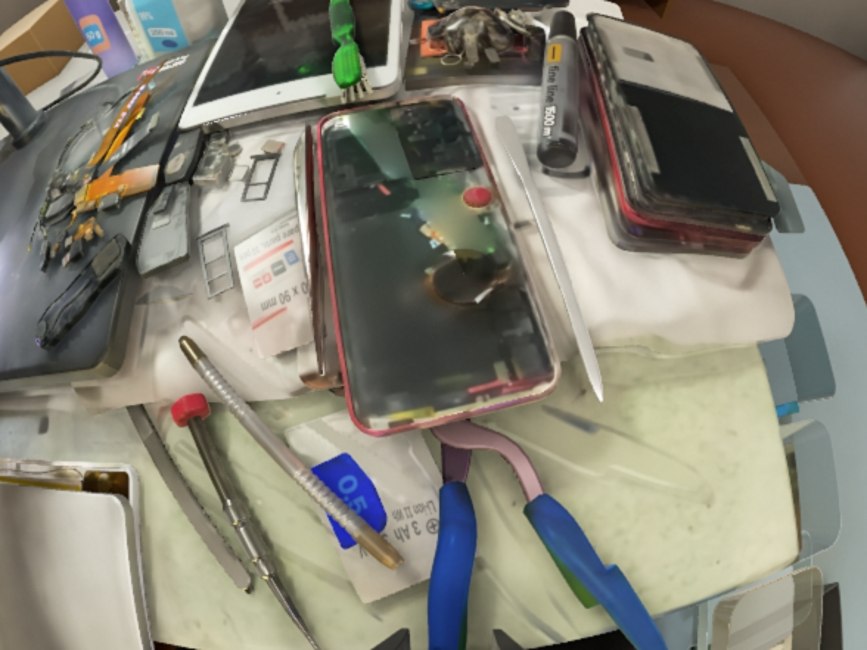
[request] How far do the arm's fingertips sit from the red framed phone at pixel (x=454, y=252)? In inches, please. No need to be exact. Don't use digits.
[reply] Six inches.
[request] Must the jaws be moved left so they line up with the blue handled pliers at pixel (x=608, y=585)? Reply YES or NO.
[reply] NO.
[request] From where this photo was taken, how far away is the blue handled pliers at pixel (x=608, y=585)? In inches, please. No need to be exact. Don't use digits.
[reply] Six inches.
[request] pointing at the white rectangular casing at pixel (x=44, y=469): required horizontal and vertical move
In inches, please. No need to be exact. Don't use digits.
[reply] Left by nine inches and up by one inch.
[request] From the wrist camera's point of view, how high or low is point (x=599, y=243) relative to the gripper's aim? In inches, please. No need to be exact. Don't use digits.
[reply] Up by six inches.
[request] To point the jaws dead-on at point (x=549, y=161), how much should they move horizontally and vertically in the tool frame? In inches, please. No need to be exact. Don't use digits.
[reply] Right by two inches and up by seven inches.
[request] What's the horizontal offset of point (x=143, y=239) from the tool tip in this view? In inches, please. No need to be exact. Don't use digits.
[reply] Left by six inches.
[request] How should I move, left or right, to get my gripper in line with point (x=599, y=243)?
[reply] Right.
